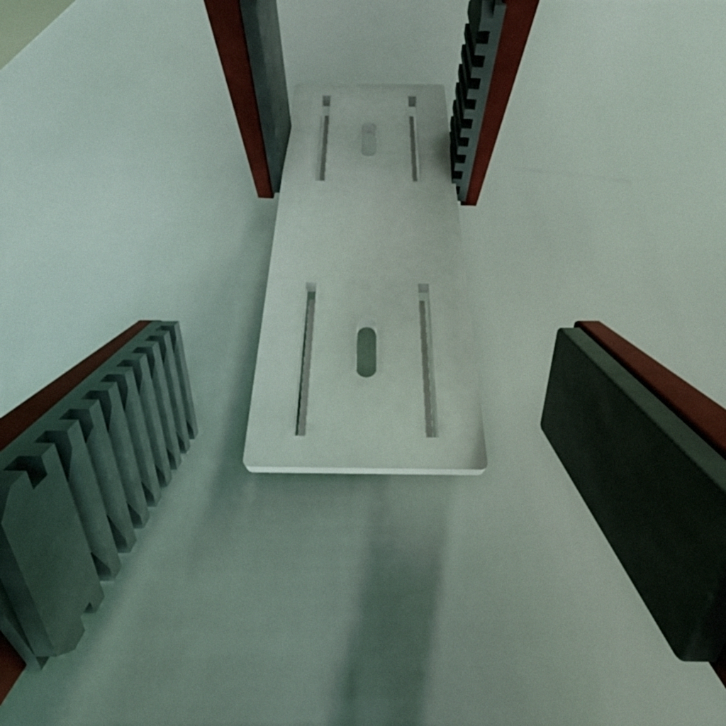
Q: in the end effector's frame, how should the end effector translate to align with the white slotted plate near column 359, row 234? Left: 0.002 metres; up: 0.016 metres.
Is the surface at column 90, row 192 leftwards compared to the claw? Yes.
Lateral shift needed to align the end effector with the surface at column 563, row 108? Right: 0.075 metres.
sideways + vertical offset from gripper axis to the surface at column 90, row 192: Left: 0.093 metres; up: 0.018 metres.
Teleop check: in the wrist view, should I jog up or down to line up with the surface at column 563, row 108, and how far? Up: 0.045 metres.
